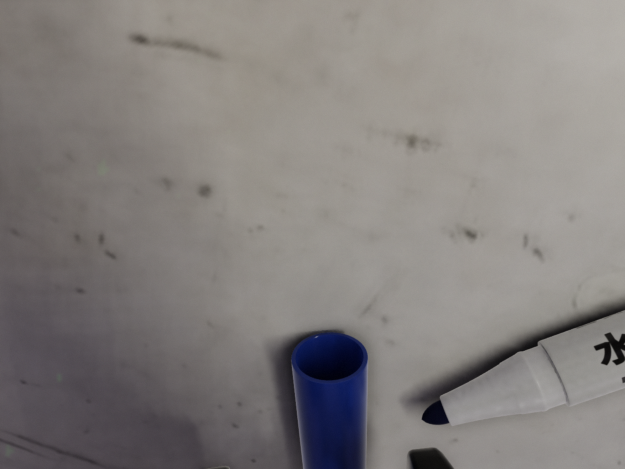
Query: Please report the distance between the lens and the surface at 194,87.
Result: roughly 8.4 cm
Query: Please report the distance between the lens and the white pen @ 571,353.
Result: roughly 10.3 cm
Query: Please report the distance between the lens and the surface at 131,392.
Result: roughly 11.3 cm
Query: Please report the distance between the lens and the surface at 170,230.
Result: roughly 9.6 cm
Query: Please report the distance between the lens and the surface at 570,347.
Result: roughly 10.3 cm
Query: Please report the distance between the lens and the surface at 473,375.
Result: roughly 11.6 cm
